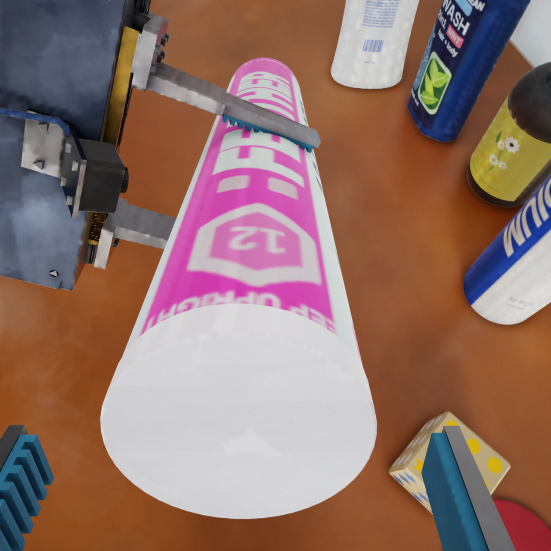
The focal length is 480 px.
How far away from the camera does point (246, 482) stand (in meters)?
0.13

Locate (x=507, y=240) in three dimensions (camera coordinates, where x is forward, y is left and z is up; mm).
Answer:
(373, -179, 27)

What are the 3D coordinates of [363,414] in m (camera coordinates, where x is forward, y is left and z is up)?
(0.118, -0.021, -0.034)

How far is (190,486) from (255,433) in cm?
2.8

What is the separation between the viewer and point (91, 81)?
204mm

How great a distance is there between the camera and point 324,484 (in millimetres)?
132

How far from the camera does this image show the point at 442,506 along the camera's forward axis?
10.5cm

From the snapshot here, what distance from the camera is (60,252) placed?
249 millimetres

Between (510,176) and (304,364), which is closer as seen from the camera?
(304,364)

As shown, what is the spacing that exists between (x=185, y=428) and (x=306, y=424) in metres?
0.03

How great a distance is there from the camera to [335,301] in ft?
0.44

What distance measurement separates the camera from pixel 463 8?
0.41m

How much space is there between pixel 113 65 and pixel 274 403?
161mm

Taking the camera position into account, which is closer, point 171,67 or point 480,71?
point 171,67

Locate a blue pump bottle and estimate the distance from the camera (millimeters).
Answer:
(437, 92), 479 millimeters

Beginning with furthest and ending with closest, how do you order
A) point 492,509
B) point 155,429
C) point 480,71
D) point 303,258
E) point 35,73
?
point 480,71, point 35,73, point 303,258, point 155,429, point 492,509

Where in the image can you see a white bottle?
(355, 60)

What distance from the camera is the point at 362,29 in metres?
0.50

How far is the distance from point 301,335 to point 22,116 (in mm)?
166
